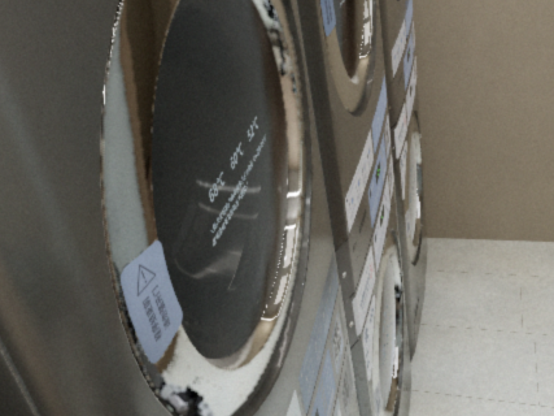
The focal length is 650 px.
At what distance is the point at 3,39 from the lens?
0.352 meters

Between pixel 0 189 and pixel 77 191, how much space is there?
0.060 m

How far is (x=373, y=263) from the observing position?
1.522 metres

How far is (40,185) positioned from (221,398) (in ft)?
1.158

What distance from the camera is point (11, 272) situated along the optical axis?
389 mm

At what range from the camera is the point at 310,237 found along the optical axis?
3.179ft

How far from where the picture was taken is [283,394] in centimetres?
84.5

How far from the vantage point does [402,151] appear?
2.055 meters

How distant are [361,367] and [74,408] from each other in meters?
1.078

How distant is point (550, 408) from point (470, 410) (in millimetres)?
251

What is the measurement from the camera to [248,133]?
0.742 meters

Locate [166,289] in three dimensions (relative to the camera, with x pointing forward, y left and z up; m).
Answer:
(0.536, 0.092, -0.067)

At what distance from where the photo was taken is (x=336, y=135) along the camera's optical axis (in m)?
1.174

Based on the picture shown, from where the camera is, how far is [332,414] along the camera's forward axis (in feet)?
3.674

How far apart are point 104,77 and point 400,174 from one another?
1.663 meters

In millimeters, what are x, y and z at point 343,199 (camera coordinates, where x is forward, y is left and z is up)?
(1235, -124, 17)

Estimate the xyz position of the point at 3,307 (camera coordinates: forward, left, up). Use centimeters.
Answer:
(39.6, 17.0, -6.2)

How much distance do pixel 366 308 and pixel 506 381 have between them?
1116 millimetres
